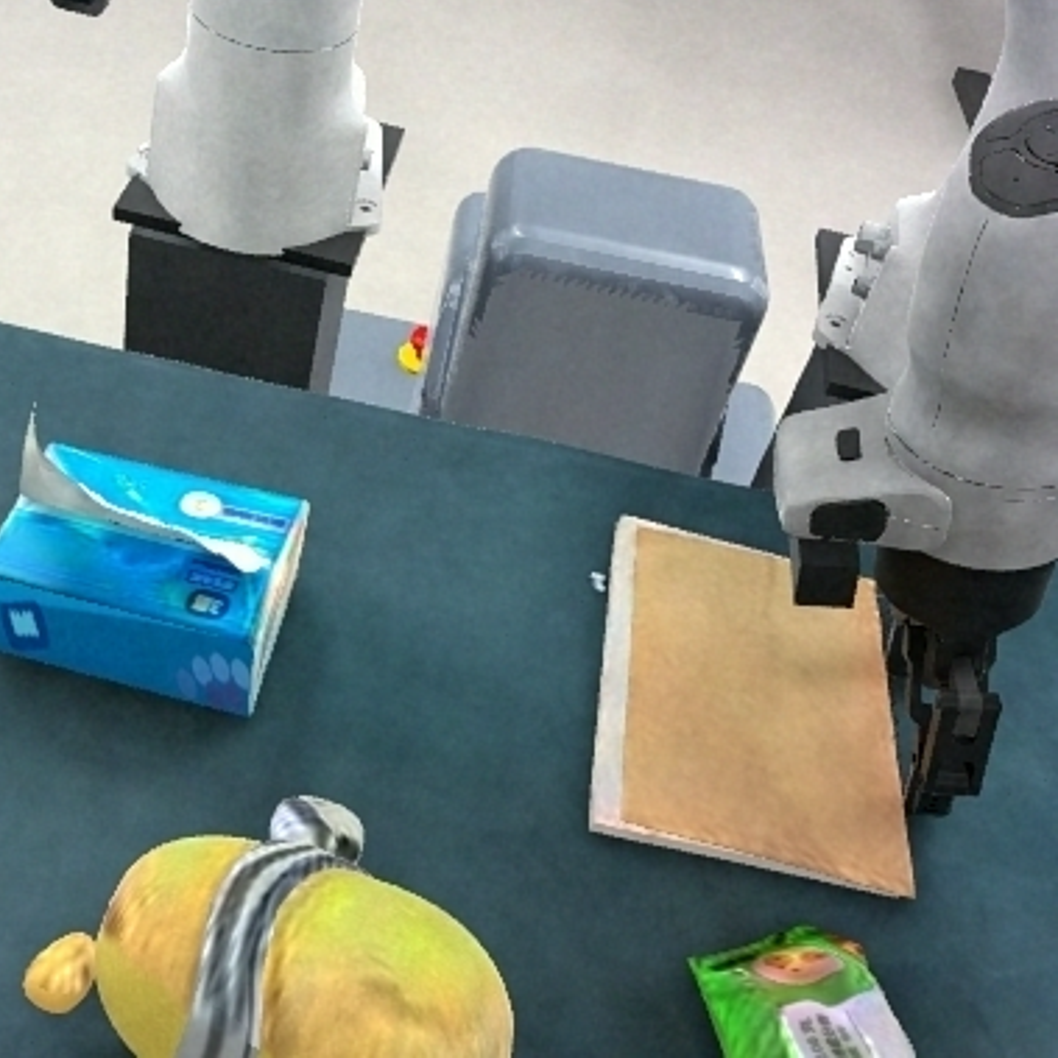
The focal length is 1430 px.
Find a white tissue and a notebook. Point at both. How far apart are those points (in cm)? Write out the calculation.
White tissue: pixel (51, 478), depth: about 67.7 cm
Notebook: pixel (696, 769), depth: about 70.2 cm
Difference across the image: about 34.2 cm
Depth difference = 70.2 - 67.7 = 2.5 cm
Distance = sqrt(difference across the image^2 + depth difference^2) = sqrt(34.2^2 + 2.5^2) = 34.3 cm
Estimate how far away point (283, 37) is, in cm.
88.5
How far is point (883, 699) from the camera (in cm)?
75.4
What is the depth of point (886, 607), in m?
0.806
